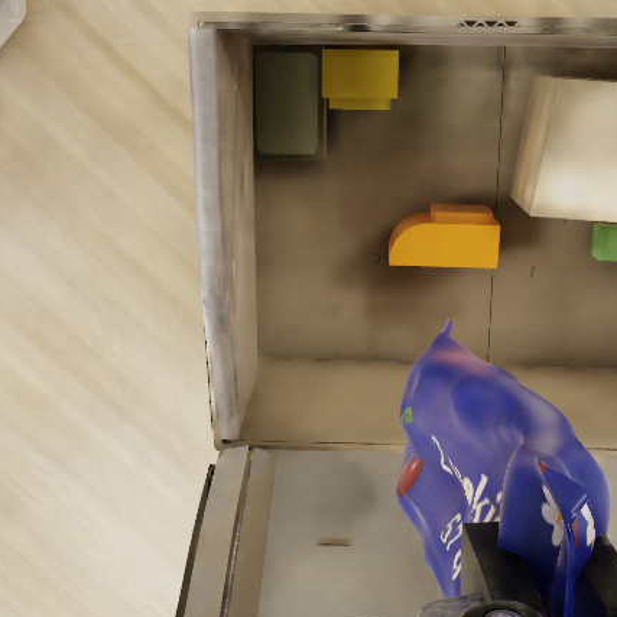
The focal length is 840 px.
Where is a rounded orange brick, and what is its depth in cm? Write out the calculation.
Location: (421, 246)
Edge pixels: (391, 233), (499, 237)
Size in pixels = √((499 - 391)² + (237 - 233)²) = 108 px
Physical size ≈ 5.0 cm
Depth = focal length × physical size / size in pixels = 840 × 5.0 / 108 = 38.9 cm
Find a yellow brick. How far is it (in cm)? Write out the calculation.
Location: (370, 68)
Edge pixels: (322, 79), (398, 79)
Size in pixels = 398 - 322 = 76 px
Physical size ≈ 3.2 cm
Depth = focal length × physical size / size in pixels = 840 × 3.2 / 76 = 35.4 cm
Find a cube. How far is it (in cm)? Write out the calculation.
Location: (604, 129)
Edge pixels: (594, 220), (605, 79)
Size in pixels = √((605 - 594)² + (220 - 79)²) = 141 px
Physical size ≈ 5.5 cm
Depth = focal length × physical size / size in pixels = 840 × 5.5 / 141 = 32.8 cm
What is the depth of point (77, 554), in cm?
47.1
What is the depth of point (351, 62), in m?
0.350
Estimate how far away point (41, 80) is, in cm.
39.4
